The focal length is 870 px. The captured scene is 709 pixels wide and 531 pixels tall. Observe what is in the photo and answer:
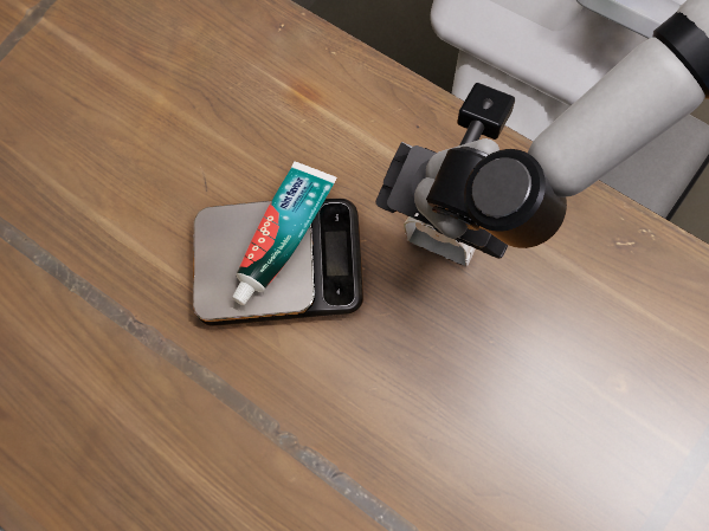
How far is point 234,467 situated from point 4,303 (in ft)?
1.210

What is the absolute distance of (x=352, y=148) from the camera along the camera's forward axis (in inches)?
43.23

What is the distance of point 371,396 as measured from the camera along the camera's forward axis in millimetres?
988

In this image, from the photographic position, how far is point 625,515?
0.911 meters

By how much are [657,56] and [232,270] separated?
0.575 metres

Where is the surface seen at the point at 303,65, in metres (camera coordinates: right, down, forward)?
(-0.067, -0.265, 1.149)

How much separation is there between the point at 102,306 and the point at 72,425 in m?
0.146

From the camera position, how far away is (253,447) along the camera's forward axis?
0.986 metres

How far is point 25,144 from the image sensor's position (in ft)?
3.819

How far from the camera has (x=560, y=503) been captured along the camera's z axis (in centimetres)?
92.3

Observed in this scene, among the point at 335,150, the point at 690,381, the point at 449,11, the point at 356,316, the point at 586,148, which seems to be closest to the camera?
the point at 586,148

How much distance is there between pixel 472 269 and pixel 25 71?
680 mm

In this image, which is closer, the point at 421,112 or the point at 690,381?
the point at 690,381

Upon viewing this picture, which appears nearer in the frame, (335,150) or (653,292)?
(653,292)

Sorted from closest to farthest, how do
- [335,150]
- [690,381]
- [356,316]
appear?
1. [690,381]
2. [356,316]
3. [335,150]

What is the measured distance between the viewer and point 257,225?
3.425 ft

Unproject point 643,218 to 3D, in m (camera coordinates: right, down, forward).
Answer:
(0.338, -0.055, 1.017)

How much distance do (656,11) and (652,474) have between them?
0.590 meters

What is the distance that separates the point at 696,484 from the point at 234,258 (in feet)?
1.860

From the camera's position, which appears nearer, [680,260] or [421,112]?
[680,260]

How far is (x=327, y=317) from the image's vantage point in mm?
1027

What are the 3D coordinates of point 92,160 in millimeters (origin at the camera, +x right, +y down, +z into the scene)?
(-343, -138, 1142)

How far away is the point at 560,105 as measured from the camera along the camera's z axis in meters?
1.426
